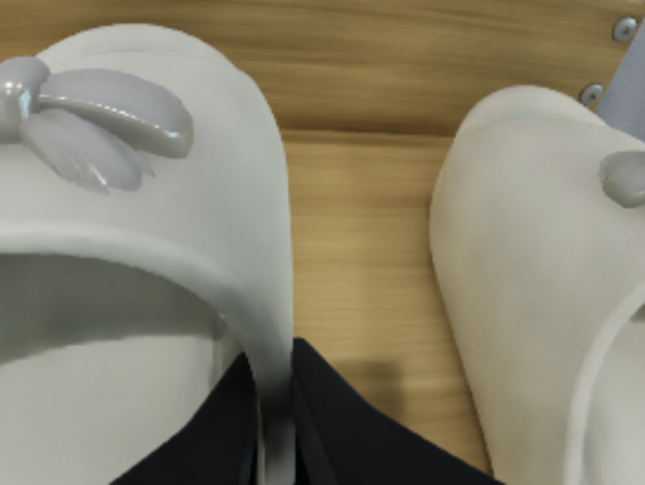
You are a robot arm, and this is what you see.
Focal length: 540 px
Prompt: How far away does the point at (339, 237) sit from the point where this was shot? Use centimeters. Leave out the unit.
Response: 18.9

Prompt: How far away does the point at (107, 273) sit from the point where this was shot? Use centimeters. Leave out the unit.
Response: 11.8

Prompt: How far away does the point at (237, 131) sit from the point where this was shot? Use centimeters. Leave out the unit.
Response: 9.9

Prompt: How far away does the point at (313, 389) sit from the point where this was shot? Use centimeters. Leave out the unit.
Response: 6.8

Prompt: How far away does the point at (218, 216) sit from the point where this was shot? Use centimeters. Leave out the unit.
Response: 7.3

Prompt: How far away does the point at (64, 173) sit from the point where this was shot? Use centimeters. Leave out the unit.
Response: 6.4

